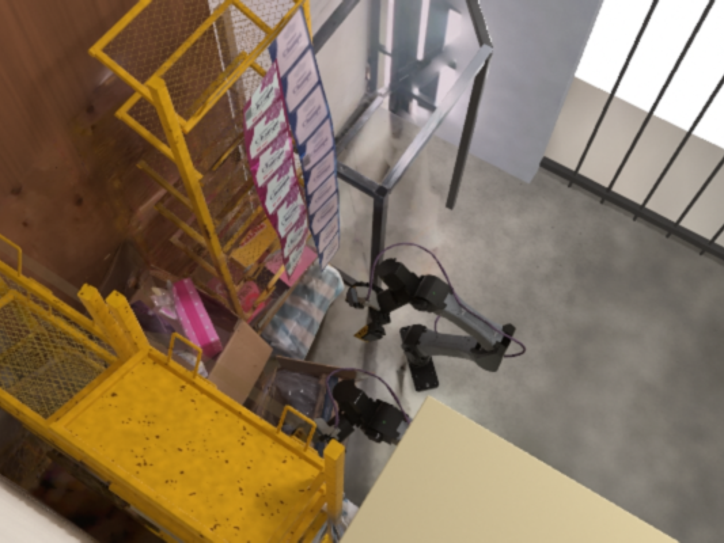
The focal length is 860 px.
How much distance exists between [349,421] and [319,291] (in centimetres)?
41.6

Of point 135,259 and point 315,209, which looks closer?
point 315,209

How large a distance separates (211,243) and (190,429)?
1.843 ft

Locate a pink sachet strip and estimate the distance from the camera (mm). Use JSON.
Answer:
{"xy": [258, 125], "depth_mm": 1389}

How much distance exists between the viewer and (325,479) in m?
1.10

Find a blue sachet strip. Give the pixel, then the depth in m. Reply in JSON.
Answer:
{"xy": [319, 166], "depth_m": 1.666}

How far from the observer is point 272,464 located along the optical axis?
1.10 meters

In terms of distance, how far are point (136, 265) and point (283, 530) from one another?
1.04 meters

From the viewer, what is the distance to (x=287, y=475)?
109.1 centimetres

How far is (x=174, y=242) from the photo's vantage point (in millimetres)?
1814

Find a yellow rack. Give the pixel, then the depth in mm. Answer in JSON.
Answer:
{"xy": [188, 436], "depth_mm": 1094}

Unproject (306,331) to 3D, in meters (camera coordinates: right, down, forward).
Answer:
(-0.143, 0.156, 2.209)

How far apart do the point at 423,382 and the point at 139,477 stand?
4.811ft

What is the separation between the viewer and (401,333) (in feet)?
8.18

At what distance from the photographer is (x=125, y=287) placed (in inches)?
75.03

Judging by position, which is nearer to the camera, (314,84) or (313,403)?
(314,84)

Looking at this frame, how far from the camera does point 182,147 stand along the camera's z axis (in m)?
1.32

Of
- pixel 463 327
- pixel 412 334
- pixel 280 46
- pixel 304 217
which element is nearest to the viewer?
pixel 280 46

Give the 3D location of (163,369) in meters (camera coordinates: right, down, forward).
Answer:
(-0.268, 0.133, 1.161)

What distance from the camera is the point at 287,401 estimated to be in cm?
219.8
